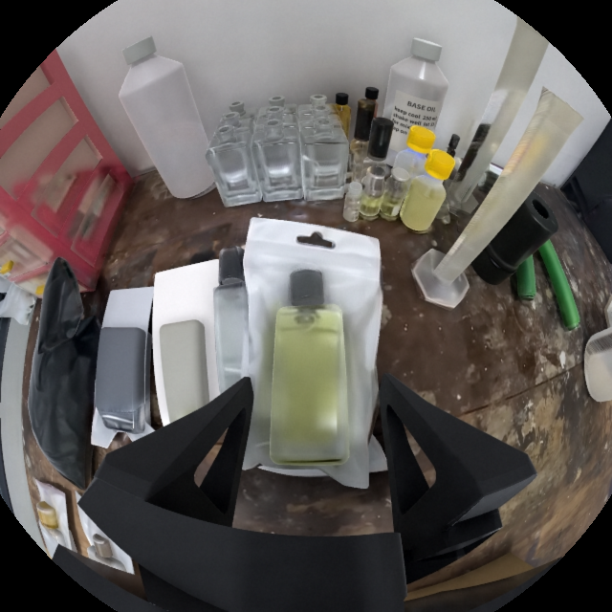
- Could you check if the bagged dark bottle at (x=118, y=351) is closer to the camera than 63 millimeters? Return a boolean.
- False
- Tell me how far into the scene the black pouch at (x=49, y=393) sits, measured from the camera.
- 101 millimeters
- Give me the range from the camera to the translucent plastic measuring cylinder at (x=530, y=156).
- 60 millimeters
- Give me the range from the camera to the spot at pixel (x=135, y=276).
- 188 millimeters
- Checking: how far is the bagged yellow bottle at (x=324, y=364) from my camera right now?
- 113 millimeters
